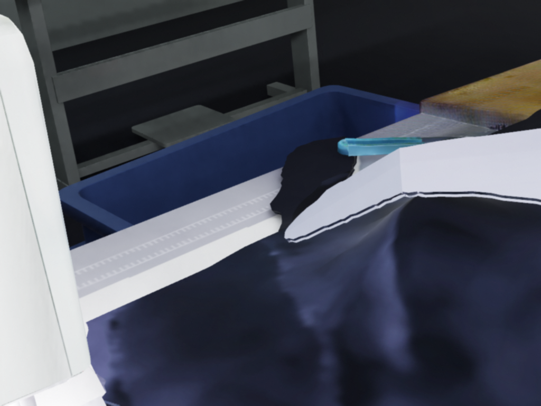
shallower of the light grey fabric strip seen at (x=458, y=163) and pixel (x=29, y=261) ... pixel (x=29, y=261)
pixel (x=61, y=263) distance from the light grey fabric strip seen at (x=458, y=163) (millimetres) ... 224
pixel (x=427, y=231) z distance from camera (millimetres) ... 424
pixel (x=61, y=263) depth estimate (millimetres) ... 356
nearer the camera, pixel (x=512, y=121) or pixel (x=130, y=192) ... pixel (x=512, y=121)
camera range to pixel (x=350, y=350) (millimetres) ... 411
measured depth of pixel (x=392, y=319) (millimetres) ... 411
